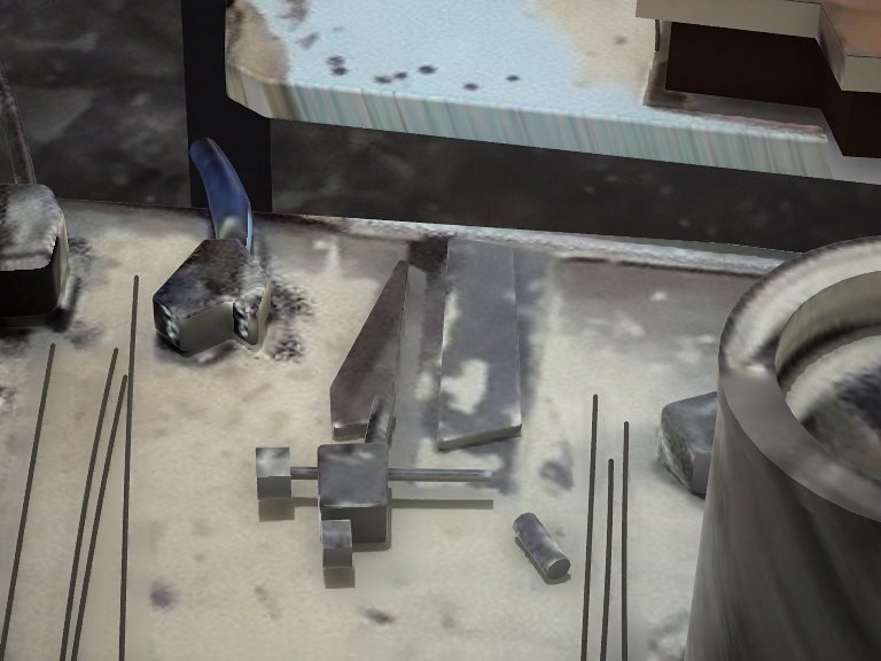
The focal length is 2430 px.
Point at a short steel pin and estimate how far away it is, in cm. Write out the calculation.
Location: (547, 554)
Endpoints: (519, 516), (563, 575)
Size in pixels = sqrt((563 - 519)^2 + (575 - 516)^2) = 74 px
True size ≈ 2.2 cm
Depth = focal length * true size / size in pixels = 2430 * 2.2 / 74 = 72.2 cm
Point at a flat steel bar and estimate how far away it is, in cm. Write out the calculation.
Location: (482, 375)
Endpoints: (442, 342), (518, 346)
Size in pixels = sqrt((518 - 442)^2 + (346 - 342)^2) = 76 px
True size ≈ 2.4 cm
Depth = focal length * true size / size in pixels = 2430 * 2.4 / 76 = 76.7 cm
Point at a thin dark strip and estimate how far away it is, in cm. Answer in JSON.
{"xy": [583, 655], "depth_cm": 68.1}
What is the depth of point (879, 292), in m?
0.61
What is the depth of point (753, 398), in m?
0.57
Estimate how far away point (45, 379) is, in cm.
76.4
